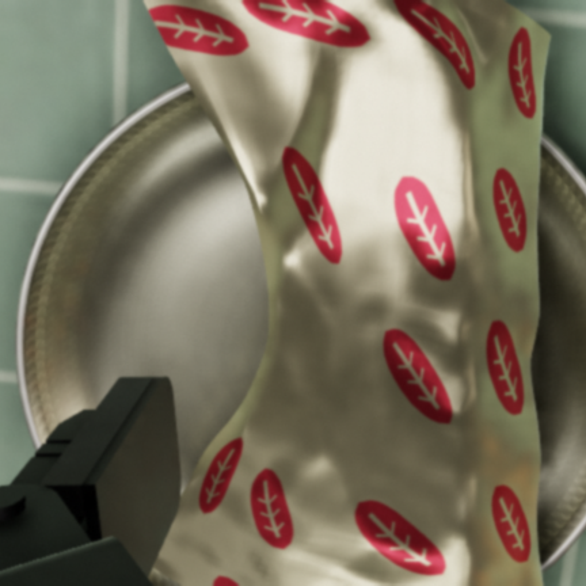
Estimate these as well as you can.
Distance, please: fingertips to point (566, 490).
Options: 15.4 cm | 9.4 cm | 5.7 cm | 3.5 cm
9.4 cm
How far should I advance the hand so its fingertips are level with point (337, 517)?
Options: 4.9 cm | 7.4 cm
4.9 cm
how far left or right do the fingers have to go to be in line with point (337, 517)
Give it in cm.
Left by 1.7 cm.
